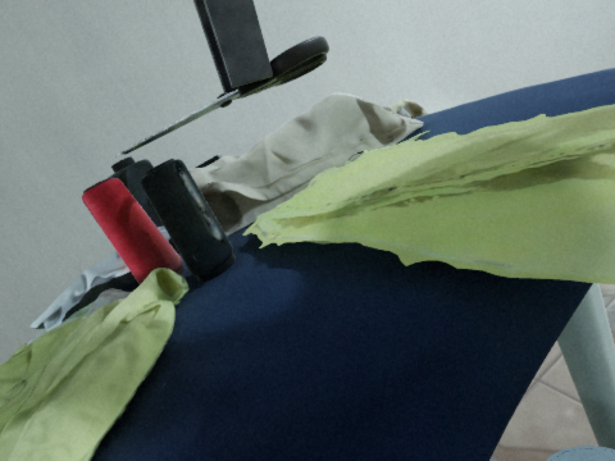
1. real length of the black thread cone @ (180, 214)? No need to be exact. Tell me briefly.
around 5 in
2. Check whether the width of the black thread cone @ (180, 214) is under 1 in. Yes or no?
No
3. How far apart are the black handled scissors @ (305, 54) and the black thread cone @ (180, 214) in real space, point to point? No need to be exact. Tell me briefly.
approx 7 in
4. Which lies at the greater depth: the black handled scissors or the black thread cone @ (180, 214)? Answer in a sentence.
The black thread cone is farther.
